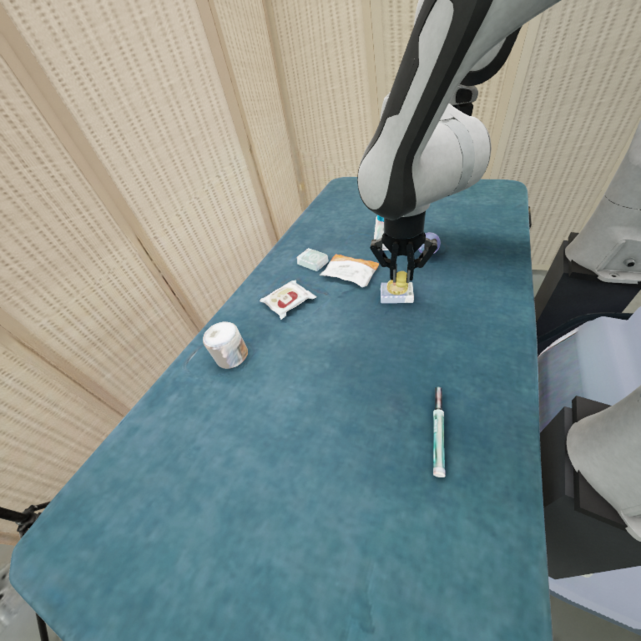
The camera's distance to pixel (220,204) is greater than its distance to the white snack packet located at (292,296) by 0.528 meters.
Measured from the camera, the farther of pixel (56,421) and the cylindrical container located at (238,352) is pixel (56,421).
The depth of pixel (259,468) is 0.480 meters.
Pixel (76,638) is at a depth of 0.370 meters.
